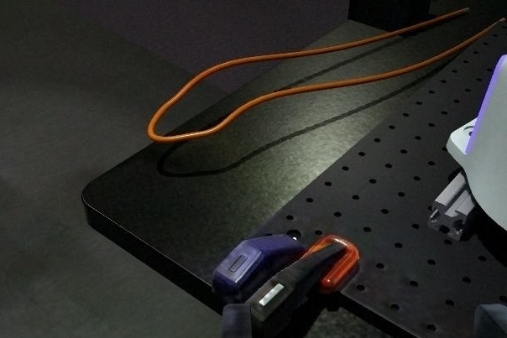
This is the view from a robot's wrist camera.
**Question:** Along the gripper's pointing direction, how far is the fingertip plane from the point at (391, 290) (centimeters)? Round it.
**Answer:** About 23 centimeters

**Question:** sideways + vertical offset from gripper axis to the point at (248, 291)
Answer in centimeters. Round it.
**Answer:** Left 3 centimeters; down 7 centimeters

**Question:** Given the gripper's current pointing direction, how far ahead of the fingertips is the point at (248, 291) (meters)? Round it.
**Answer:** About 0.19 meters

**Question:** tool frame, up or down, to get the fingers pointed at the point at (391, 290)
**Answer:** Down

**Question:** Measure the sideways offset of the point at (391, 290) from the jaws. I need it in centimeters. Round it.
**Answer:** Right 7 centimeters

